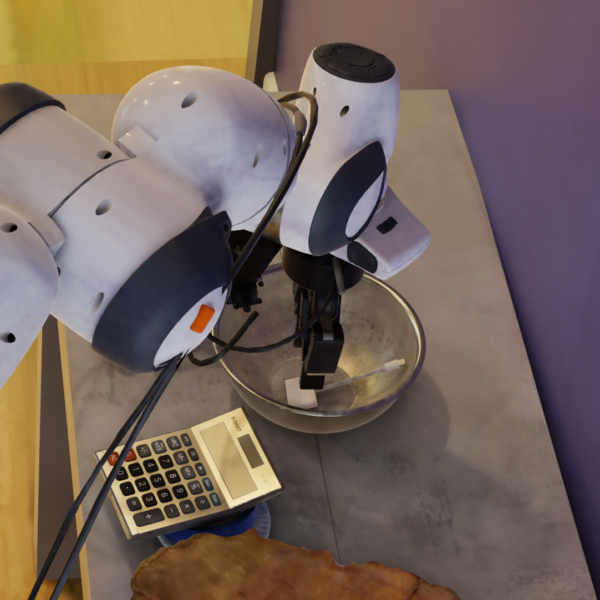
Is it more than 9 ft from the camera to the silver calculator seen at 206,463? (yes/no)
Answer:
No
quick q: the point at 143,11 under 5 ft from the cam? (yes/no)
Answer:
No
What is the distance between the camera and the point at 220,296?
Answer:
4.7 ft
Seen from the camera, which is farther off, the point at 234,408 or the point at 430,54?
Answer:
The point at 430,54
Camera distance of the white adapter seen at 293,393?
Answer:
6.9 ft
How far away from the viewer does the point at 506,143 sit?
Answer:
7.3 ft
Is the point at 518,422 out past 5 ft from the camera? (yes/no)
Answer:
Yes
